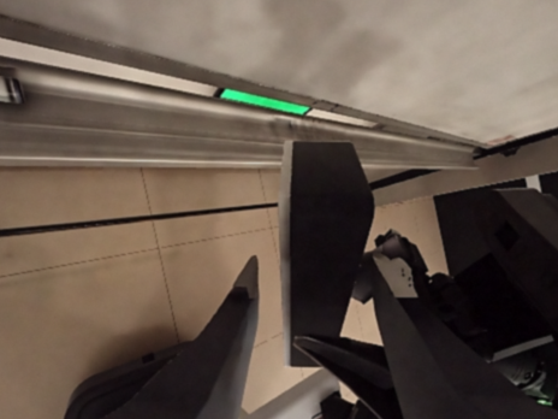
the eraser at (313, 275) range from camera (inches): 3
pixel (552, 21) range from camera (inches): 10
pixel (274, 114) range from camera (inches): 13
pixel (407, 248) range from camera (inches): 7
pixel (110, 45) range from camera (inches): 8
